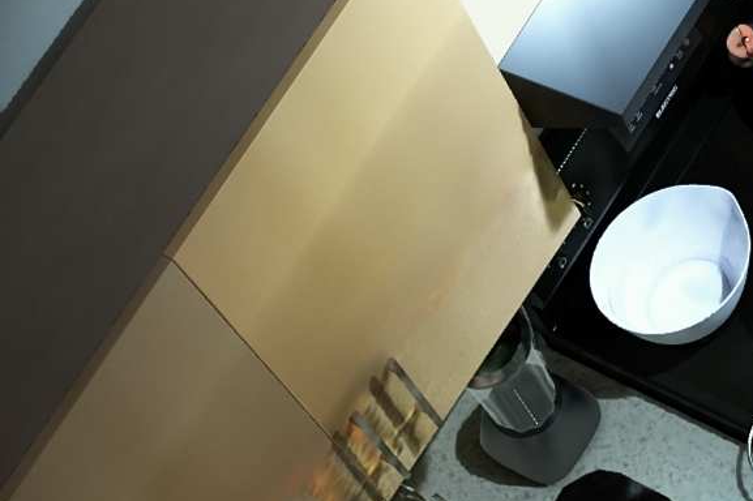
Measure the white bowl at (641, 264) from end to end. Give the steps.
Real size ≈ 25.8 cm
Opposite edges: (670, 187), (670, 344)
Size in the image = 344 - 187 = 157 px
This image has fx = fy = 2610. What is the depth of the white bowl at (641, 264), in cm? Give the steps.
Depth = focal length * real size / size in the image = 2610 * 25.8 / 157 = 428.9 cm
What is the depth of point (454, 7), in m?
3.246
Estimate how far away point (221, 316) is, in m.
3.090
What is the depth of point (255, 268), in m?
3.101
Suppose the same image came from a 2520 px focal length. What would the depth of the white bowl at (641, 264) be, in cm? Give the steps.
Depth = focal length * real size / size in the image = 2520 * 25.8 / 157 = 414.1 cm
